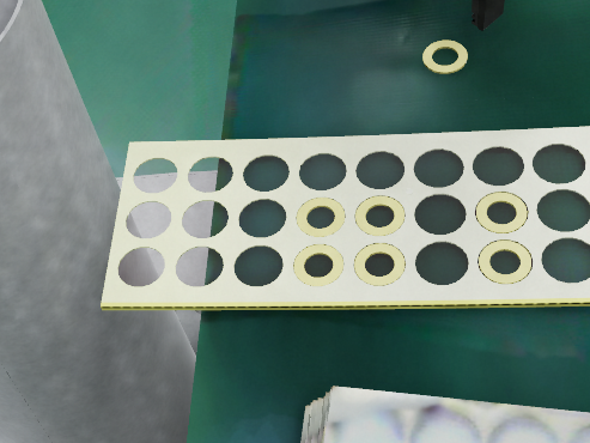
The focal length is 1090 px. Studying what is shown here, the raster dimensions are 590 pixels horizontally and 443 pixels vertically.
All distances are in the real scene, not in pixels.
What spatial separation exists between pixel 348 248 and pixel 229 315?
65 mm

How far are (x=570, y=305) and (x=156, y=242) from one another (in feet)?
0.647

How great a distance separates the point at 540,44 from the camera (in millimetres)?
586

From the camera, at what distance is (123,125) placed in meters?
1.589

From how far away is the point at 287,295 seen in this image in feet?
1.667

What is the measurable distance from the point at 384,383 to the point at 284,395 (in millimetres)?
45

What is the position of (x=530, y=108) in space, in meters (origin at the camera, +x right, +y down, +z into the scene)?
(0.120, -0.058, 0.561)

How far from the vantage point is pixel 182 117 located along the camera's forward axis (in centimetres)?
158.4

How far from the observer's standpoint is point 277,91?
588mm

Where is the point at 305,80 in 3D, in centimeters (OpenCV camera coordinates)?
(0.6, -7.6, 59.0)

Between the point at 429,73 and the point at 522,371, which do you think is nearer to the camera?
the point at 522,371

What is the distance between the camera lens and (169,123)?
1580 mm

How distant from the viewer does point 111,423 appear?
0.799m

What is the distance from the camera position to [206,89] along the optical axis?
161.2 cm

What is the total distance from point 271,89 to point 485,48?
0.383 ft

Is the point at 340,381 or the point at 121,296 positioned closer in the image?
the point at 340,381

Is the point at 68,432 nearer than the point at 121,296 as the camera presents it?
No
